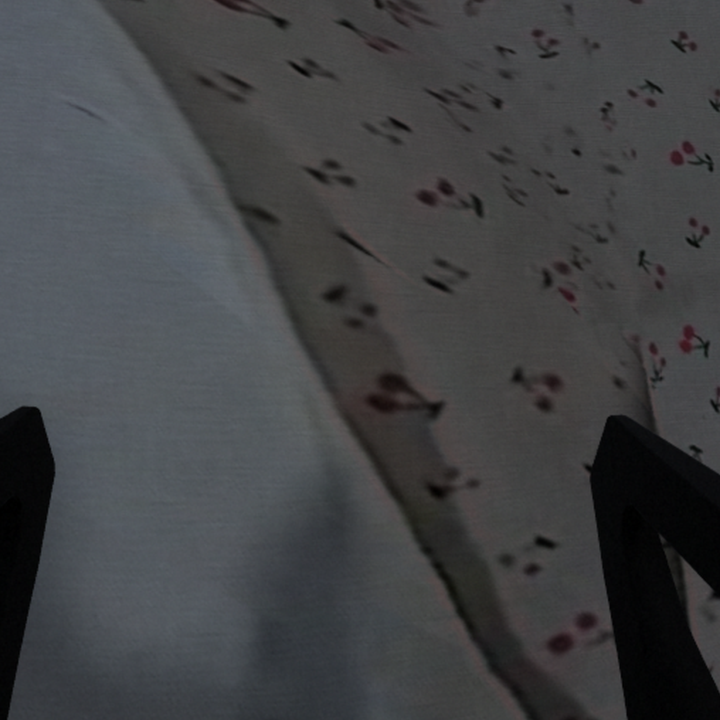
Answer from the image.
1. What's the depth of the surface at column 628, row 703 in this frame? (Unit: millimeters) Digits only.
101
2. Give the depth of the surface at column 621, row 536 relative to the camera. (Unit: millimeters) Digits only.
107
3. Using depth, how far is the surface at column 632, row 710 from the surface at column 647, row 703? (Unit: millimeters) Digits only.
5
